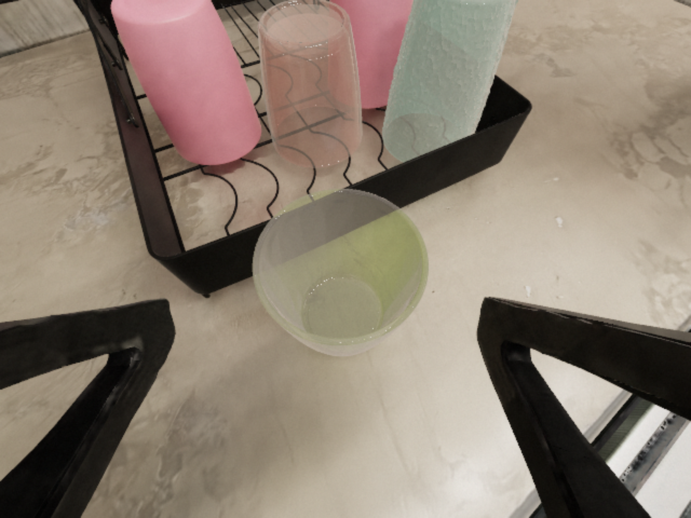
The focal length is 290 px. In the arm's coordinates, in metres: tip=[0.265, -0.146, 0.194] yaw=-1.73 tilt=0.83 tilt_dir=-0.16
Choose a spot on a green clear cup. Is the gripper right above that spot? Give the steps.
Green clear cup: at (319, 259)
Going straight down, the gripper lands at: (336, 376)
Gap right in the picture ≈ -0.012 m
Gap up in the picture ≈ 0.073 m
Picture right, in the arm's axes = (cos(yaw), sin(yaw)) = (cos(-1.73), sin(-1.73)) = (-0.159, -0.987)
Picture up, in the arm's axes = (-sin(yaw), cos(yaw)) = (0.987, -0.159)
Move = gap right × picture right + gap up × picture up = -0.012 × (-0.159, -0.987) + 0.073 × (0.987, -0.159) = (0.074, 0.000) m
Goal = tip + move = (0.265, -0.146) + (0.074, 0.000) = (0.339, -0.146) m
Distance to move = √(0.074² + 0.000²) = 0.074 m
Lined up (within 0.02 m)? 0.074 ≥ 0.02, so no
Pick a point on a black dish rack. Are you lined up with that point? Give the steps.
Black dish rack: at (216, 255)
Going straight down, the gripper lands at: (336, 376)
Gap right in the picture ≈ -0.068 m
Gap up in the picture ≈ 0.058 m
Picture right, in the arm's axes = (cos(yaw), sin(yaw)) = (cos(-1.73), sin(-1.73)) = (-0.159, -0.987)
Picture up, in the arm's axes = (-sin(yaw), cos(yaw)) = (0.987, -0.159)
Move = gap right × picture right + gap up × picture up = -0.068 × (-0.159, -0.987) + 0.058 × (0.987, -0.159) = (0.068, 0.058) m
Goal = tip + move = (0.265, -0.146) + (0.068, 0.058) = (0.333, -0.088) m
Distance to move = √(0.068² + 0.058²) = 0.089 m
Lined up (within 0.02 m)? 0.089 ≥ 0.02, so no
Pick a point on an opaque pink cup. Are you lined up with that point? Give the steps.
Opaque pink cup: at (208, 96)
Going straight down, the gripper lands at: (336, 376)
Gap right in the picture ≈ -0.090 m
Gap up in the picture ≈ 0.178 m
Picture right, in the arm's axes = (cos(yaw), sin(yaw)) = (cos(-1.73), sin(-1.73)) = (-0.159, -0.987)
Picture up, in the arm's axes = (-sin(yaw), cos(yaw)) = (0.987, -0.159)
Move = gap right × picture right + gap up × picture up = -0.090 × (-0.159, -0.987) + 0.178 × (0.987, -0.159) = (0.190, 0.061) m
Goal = tip + move = (0.265, -0.146) + (0.190, 0.061) = (0.455, -0.085) m
Distance to move = √(0.190² + 0.061²) = 0.200 m
Lined up (within 0.02 m)? 0.200 ≥ 0.02, so no
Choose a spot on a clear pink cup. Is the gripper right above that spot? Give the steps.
Clear pink cup: at (298, 45)
Going straight down, the gripper lands at: (336, 376)
Gap right in the picture ≈ -0.022 m
Gap up in the picture ≈ 0.176 m
Picture right, in the arm's axes = (cos(yaw), sin(yaw)) = (cos(-1.73), sin(-1.73)) = (-0.159, -0.987)
Picture up, in the arm's axes = (-sin(yaw), cos(yaw)) = (0.987, -0.159)
Move = gap right × picture right + gap up × picture up = -0.022 × (-0.159, -0.987) + 0.176 × (0.987, -0.159) = (0.177, -0.006) m
Goal = tip + move = (0.265, -0.146) + (0.177, -0.006) = (0.442, -0.152) m
Distance to move = √(0.177² + (-0.006)²) = 0.177 m
Lined up (within 0.02 m)? 0.177 ≥ 0.02, so no
